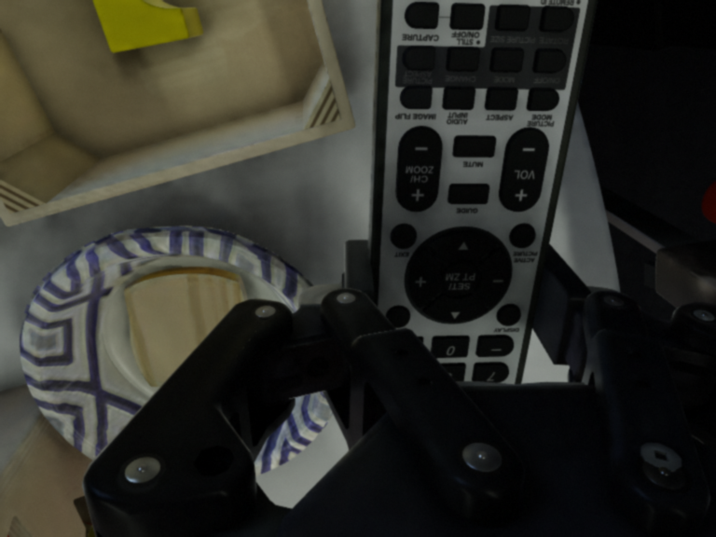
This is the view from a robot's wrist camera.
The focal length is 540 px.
Of the yellow block at <155, 27> and the spot at pixel <650, 134>, which is a longer way from the camera?
A: the yellow block at <155, 27> B: the spot at pixel <650, 134>
B
please estimate depth for the spot at pixel <704, 189>
A: 53.0 centimetres B: 110.7 centimetres C: 76.6 centimetres D: 36.7 centimetres
B
distance from the spot at pixel <579, 134> to the yellow block at <155, 27>?
A: 19.4 centimetres B: 29.8 centimetres C: 70.7 centimetres D: 45.9 centimetres
A
